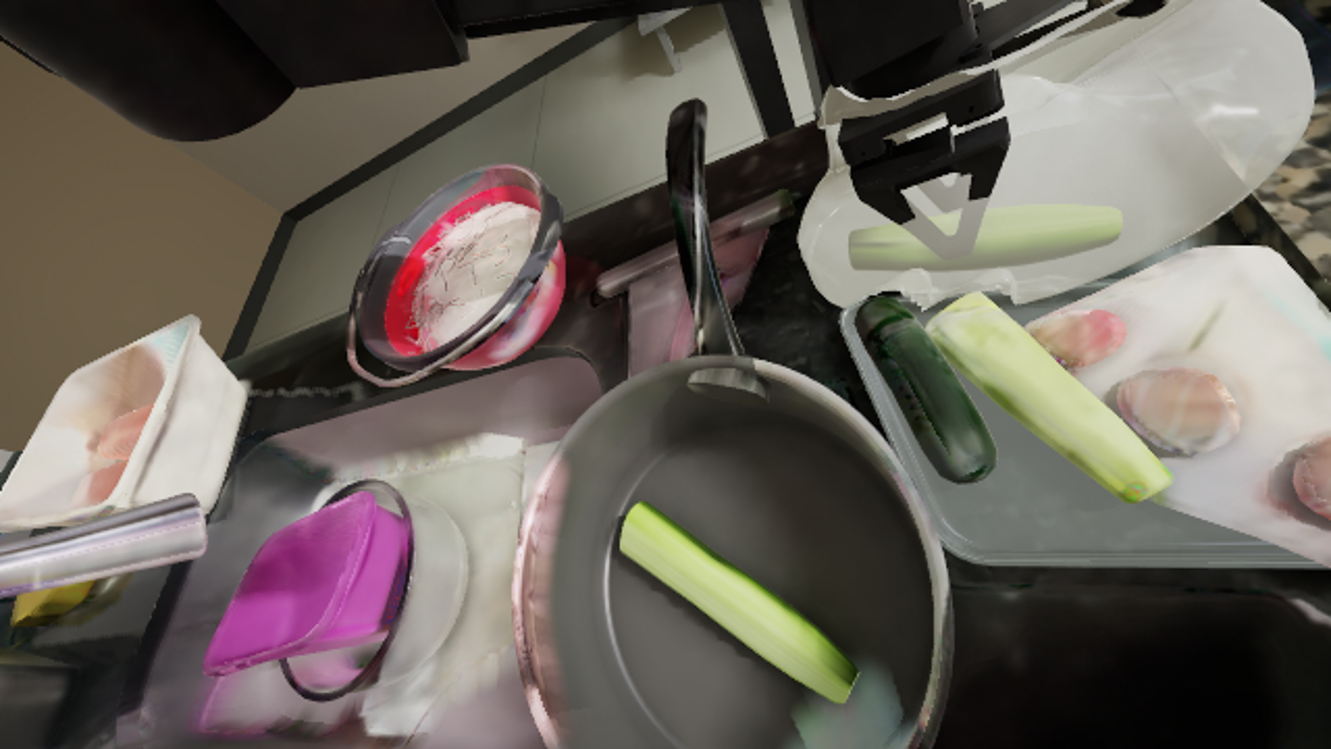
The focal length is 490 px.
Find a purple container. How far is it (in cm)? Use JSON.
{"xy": [337, 591], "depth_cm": 44.6}
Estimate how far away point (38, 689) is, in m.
0.564
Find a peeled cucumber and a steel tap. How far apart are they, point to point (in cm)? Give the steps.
Peeled cucumber: pixel (1009, 367), depth ≈ 25.8 cm
Steel tap: pixel (136, 550), depth ≈ 28.9 cm
Offset across the image ≈ 50.7 cm
Depth offset = 28.9 − 25.8 = 3.1 cm
Straight-line distance = √(offset across the image² + depth offset²) = √(50.7² + 3.1²) = 50.8 cm
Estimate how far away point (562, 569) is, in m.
0.301
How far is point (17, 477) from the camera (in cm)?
67.3
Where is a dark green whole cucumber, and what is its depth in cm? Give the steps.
Location: (945, 396)
Opposite edges: (875, 297), (978, 480)
Apparent size = √((978 − 875)² + (480 − 297)²) = 210 px
True size ≈ 11.7 cm
Distance from the camera = focal length × true size / apparent size = 490 × 11.7 / 210 = 27.3 cm
